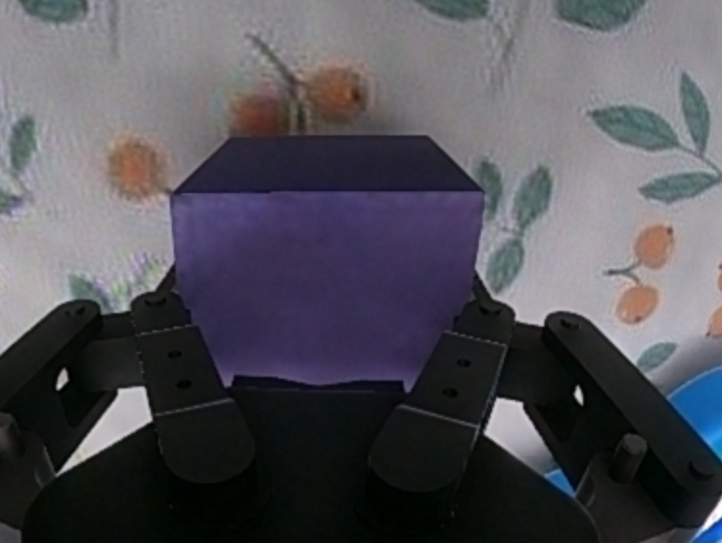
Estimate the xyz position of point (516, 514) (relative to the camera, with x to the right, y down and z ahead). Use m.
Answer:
(0.022, 0.033, 0.064)

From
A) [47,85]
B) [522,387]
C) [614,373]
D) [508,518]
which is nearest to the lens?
[508,518]

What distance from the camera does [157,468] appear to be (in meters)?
0.067

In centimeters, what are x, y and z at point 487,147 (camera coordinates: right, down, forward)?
(4.8, -4.6, 18.8)

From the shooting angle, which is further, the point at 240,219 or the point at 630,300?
the point at 630,300

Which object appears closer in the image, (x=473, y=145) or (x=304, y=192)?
(x=304, y=192)

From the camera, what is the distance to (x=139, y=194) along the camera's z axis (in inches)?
7.40

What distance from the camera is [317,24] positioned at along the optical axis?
166 millimetres

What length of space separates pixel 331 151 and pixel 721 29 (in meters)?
0.181

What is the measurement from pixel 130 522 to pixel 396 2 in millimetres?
171

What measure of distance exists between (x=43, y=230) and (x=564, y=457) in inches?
8.02

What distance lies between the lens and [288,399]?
8.5 centimetres

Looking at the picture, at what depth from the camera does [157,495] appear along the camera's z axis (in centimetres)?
6.3

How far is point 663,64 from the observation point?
0.574 feet

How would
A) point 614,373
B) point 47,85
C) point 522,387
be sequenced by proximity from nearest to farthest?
point 614,373
point 522,387
point 47,85

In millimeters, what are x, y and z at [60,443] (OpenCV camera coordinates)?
(-61, 36, 90)

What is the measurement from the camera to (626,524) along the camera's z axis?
68 millimetres

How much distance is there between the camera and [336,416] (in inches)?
3.23

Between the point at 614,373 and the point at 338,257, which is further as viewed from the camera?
the point at 338,257

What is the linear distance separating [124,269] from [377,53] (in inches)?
5.13

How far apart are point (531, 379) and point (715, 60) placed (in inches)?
6.79

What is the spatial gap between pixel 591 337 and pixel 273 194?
0.248 feet

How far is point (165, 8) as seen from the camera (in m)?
0.159
